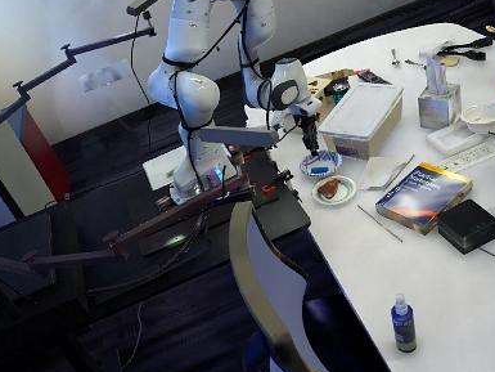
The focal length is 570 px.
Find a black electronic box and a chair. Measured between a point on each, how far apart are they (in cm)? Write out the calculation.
Black electronic box: at (475, 224), depth ≈ 158.1 cm
Chair: at (331, 363), depth ≈ 172.7 cm
Gap in the image plane ≈ 57.3 cm
Depth gap = 172.7 - 158.1 = 14.6 cm
Total distance = √(gap in the image plane² + depth gap²) = √(57.3² + 14.6²) = 59.1 cm
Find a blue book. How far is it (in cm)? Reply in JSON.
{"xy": [449, 188], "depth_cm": 174.7}
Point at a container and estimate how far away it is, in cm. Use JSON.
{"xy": [355, 107], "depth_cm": 208.5}
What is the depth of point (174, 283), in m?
1.61
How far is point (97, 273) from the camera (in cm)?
172.6
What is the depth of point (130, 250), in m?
1.77
